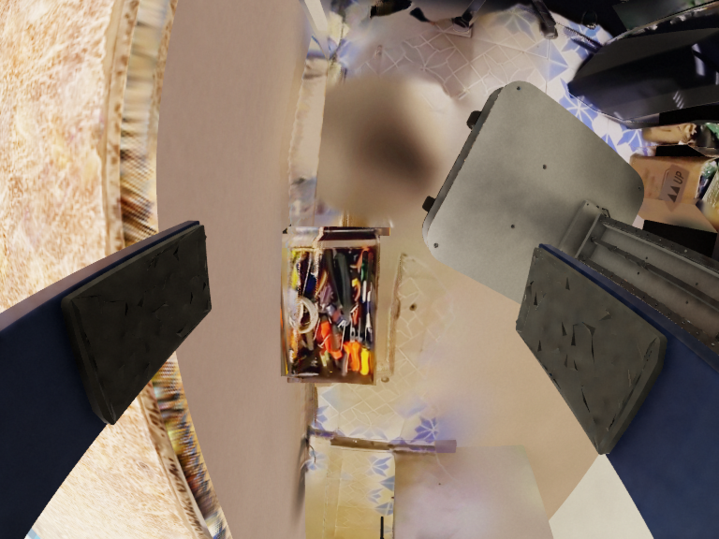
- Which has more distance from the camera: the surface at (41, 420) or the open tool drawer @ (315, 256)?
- the open tool drawer @ (315, 256)
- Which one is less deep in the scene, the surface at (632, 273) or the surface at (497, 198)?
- the surface at (632, 273)
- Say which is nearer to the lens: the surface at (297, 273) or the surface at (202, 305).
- the surface at (202, 305)
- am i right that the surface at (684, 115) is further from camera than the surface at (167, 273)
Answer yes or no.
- yes
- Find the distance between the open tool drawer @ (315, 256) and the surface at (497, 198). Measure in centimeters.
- 46 centimetres
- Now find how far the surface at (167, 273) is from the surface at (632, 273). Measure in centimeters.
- 84 centimetres
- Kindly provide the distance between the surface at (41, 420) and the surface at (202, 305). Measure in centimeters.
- 6 centimetres
